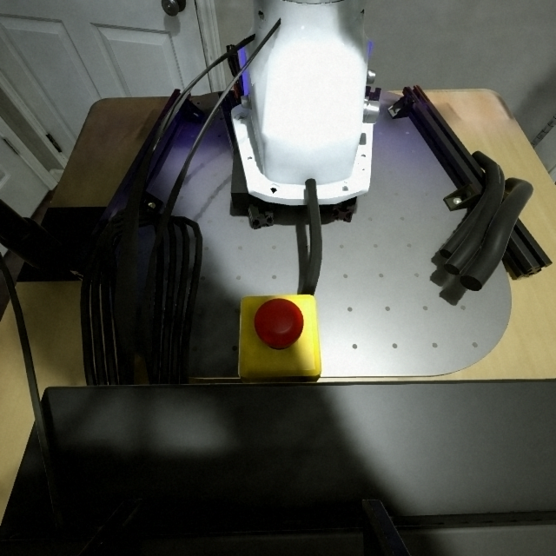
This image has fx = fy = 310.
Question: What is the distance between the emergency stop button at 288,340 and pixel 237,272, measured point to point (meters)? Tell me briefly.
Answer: Measured point to point, the emergency stop button at 288,340 and pixel 237,272 are 0.149 m apart.

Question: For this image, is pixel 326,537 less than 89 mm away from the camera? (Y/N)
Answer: N

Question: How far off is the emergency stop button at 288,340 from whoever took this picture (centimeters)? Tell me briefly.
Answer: The estimated depth of the emergency stop button at 288,340 from the camera is 22.4 cm.

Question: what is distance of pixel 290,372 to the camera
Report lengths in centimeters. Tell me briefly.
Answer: The depth of pixel 290,372 is 24.4 cm.

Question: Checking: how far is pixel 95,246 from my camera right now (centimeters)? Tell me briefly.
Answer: The estimated depth of pixel 95,246 from the camera is 32.9 cm.

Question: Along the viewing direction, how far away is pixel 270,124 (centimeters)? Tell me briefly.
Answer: Along the camera's viewing axis, pixel 270,124 is 30.4 cm out.

